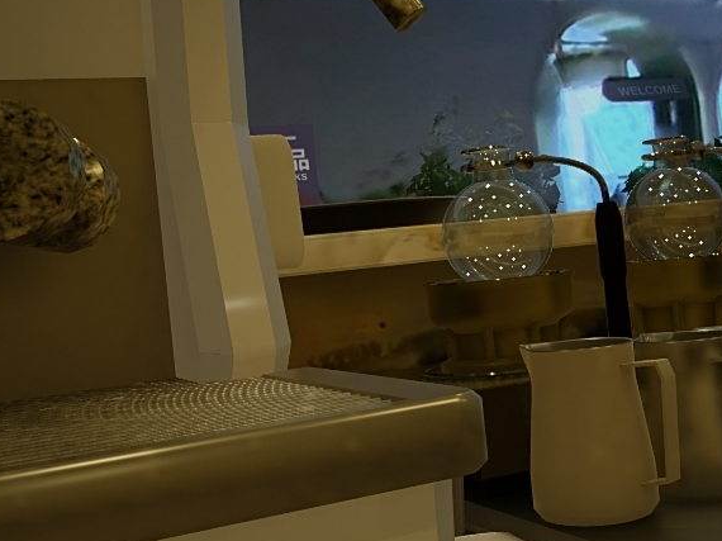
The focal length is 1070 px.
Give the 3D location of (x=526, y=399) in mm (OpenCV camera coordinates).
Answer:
(124, 97, 800)

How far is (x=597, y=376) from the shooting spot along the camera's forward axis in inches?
27.23

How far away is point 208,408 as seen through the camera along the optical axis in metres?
0.394

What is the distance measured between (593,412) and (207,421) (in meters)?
0.385

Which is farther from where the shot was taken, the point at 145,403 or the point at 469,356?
the point at 469,356

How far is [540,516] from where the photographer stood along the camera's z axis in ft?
2.401

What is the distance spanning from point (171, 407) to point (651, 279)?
2.041 feet

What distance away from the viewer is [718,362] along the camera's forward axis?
0.721 metres

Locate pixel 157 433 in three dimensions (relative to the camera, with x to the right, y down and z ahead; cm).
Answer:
(-6.5, 5.3, 34.9)

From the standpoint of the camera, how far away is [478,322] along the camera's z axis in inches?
33.78

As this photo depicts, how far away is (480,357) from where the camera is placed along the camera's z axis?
0.873m

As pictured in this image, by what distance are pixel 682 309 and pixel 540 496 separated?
308mm

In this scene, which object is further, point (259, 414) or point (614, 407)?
point (614, 407)

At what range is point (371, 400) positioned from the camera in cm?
37.0

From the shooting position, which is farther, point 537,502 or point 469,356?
point 469,356

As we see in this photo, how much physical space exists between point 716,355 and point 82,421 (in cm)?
47.0

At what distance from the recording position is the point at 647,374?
74.2cm

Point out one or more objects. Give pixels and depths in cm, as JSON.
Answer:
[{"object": "beige milk pitcher", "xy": [608, 455], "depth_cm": 68.7}, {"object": "siphon coffee maker", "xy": [517, 233], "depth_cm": 86.2}]
